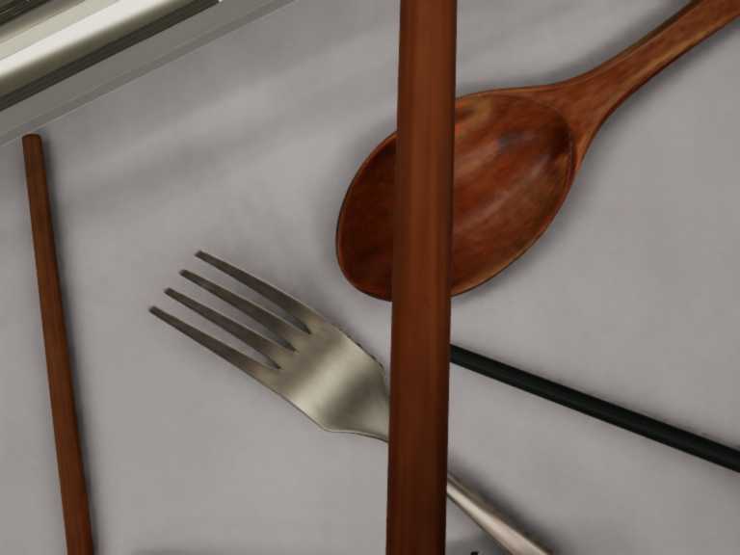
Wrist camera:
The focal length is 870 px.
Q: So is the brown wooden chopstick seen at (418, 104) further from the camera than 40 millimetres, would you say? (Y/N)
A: Y.
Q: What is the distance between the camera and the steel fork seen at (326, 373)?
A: 223 millimetres.
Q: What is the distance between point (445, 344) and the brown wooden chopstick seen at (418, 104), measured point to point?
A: 26 millimetres.
